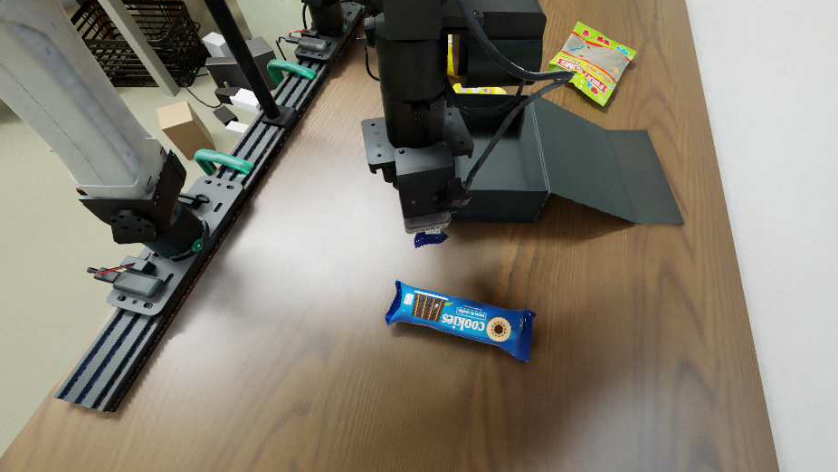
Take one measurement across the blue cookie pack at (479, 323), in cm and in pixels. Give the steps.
Actual size ≈ 17.7 cm
Edges: (392, 301), (531, 336)
Apparent size = √((531 - 392)² + (336 - 301)²) = 143 px
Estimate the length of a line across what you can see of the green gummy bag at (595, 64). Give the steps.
Actual size ≈ 13.1 cm
Edges: (564, 45), (619, 78)
Apparent size = √((619 - 564)² + (78 - 45)²) = 64 px
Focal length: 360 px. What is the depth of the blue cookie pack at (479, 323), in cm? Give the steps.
Distance = focal length · actual size / apparent size = 360 · 17.7 / 143 = 44.6 cm
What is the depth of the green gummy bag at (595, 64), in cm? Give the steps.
Distance = focal length · actual size / apparent size = 360 · 13.1 / 64 = 73.7 cm
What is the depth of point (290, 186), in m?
0.57
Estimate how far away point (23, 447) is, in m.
0.38
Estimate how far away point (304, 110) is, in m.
0.65
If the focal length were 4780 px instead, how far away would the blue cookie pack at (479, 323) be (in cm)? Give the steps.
Distance = focal length · actual size / apparent size = 4780 · 17.7 / 143 = 591.7 cm
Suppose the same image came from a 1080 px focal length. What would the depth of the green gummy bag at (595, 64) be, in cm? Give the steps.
Distance = focal length · actual size / apparent size = 1080 · 13.1 / 64 = 221.1 cm
